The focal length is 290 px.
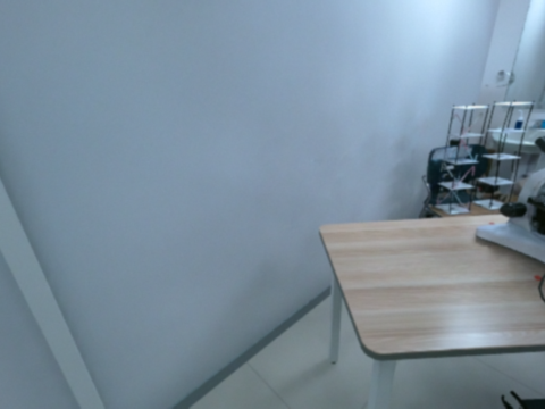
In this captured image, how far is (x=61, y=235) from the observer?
750 mm

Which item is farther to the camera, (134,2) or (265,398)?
(265,398)

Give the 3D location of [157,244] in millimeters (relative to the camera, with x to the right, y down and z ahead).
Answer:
(-377, 132, 939)

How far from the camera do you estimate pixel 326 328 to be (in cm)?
157.6

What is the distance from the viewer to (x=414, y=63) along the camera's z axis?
1.771 metres

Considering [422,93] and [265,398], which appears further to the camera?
[422,93]

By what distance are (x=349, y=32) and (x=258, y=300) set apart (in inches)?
51.09

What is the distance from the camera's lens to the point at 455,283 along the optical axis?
80.7 centimetres

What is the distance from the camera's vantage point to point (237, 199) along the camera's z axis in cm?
111.6

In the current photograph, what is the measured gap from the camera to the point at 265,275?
1.349 metres

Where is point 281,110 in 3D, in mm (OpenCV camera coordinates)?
(33, -372, 1143)

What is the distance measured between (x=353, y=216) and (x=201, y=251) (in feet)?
3.418

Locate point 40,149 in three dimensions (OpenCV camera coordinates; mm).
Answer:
(-546, -129, 674)

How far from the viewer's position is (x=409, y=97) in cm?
184.0

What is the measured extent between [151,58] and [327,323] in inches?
58.74

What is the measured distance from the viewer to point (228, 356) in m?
1.328

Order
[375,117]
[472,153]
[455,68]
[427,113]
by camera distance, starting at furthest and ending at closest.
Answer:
[455,68]
[427,113]
[472,153]
[375,117]

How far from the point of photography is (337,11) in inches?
47.57

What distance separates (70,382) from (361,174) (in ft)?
5.153

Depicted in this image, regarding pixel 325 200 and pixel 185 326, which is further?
pixel 325 200

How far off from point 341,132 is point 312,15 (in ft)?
1.748

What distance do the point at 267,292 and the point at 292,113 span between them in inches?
33.02

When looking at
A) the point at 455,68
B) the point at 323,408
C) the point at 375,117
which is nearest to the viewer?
the point at 323,408
